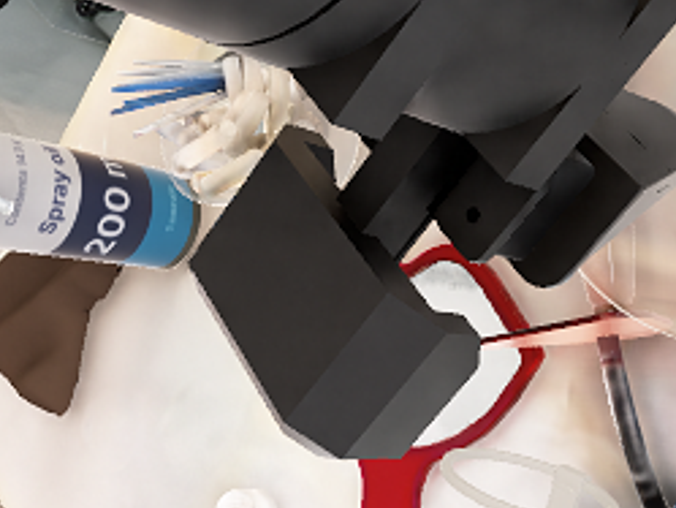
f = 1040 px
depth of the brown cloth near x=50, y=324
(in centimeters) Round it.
~59 centimeters
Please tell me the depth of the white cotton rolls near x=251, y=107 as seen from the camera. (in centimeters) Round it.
~45 centimeters
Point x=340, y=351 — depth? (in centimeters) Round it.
~19 centimeters
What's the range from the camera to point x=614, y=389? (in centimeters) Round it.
~36 centimeters
